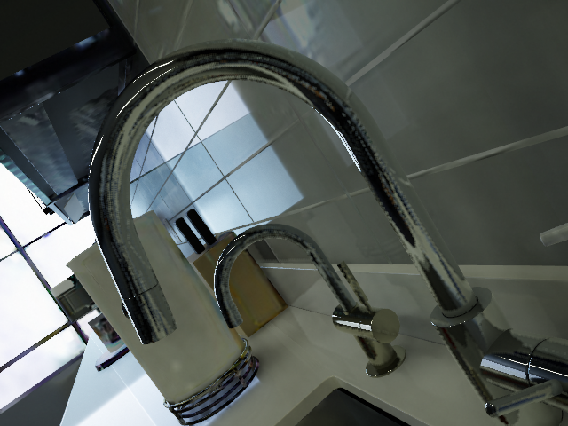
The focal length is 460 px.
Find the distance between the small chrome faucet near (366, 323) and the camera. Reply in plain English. Estimated at 0.509 m.
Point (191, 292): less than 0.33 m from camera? no
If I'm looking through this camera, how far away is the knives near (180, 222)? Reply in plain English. 0.969 m from the camera.
